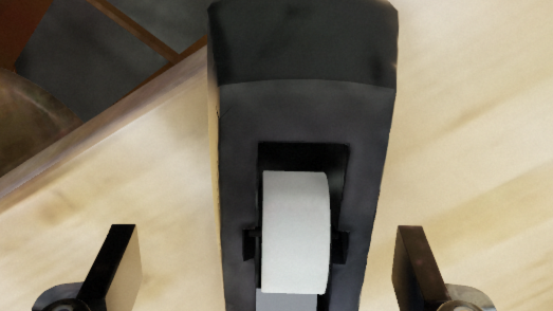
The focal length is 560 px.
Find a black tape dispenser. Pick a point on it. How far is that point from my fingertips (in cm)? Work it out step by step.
Where the fingertips would meet: pixel (266, 233), depth ~ 18.7 cm
Black tape dispenser: pixel (286, 187), depth ~ 16.8 cm
Ahead = object depth - fingertip depth = 16.8 - 18.7 = -1.9 cm
Right of the fingertips ~ 0.6 cm
Down from the fingertips ~ -1.6 cm
Distance = sqrt(ahead**2 + right**2 + down**2) = sqrt((-1.9)**2 + 0.6**2 + (-1.6)**2) = 2.6 cm
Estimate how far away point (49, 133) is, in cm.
55.7
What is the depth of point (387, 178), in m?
0.218
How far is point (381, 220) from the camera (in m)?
0.227
